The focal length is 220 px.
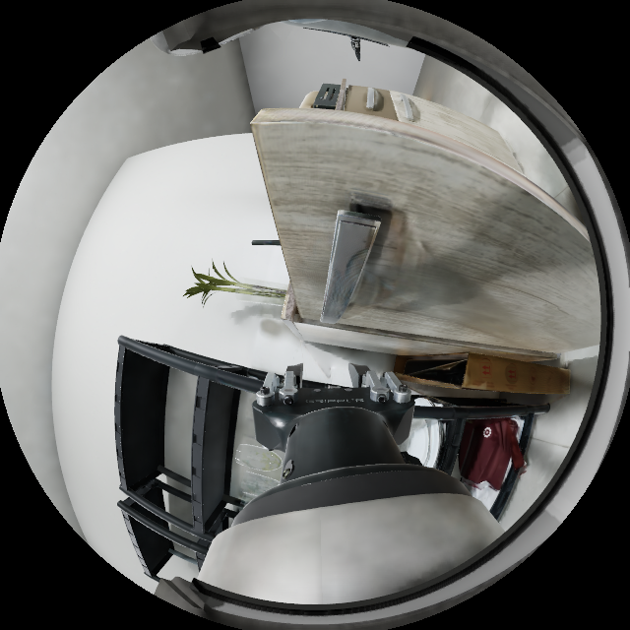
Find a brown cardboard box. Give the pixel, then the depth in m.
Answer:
(491, 368), 0.383 m

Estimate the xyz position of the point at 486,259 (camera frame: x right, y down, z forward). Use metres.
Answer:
(0.121, -0.039, 0.121)

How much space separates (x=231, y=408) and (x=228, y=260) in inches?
22.52

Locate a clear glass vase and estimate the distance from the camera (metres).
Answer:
(243, 286), 0.653 metres

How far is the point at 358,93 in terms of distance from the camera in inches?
20.90

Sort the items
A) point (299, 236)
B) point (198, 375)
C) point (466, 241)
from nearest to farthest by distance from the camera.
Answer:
point (466, 241) → point (299, 236) → point (198, 375)

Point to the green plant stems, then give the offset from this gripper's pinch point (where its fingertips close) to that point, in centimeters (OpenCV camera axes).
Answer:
[213, 280], offset (-32.7, -16.1, 40.5)

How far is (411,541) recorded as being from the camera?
0.055 ft

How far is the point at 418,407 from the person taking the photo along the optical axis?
1.523 feet

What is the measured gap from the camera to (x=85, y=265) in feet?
2.828

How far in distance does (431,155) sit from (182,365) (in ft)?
1.976

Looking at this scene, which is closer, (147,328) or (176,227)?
(147,328)

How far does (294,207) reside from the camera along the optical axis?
11.6 cm

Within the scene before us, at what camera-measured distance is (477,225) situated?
95mm

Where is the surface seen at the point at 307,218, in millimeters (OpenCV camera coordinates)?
(-4, -58, 124)

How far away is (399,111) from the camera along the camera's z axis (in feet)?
1.661

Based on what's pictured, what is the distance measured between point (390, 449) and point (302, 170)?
0.390 feet

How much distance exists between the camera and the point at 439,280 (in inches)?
6.59

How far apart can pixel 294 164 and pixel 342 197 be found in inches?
1.19

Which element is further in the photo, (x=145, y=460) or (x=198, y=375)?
(x=145, y=460)
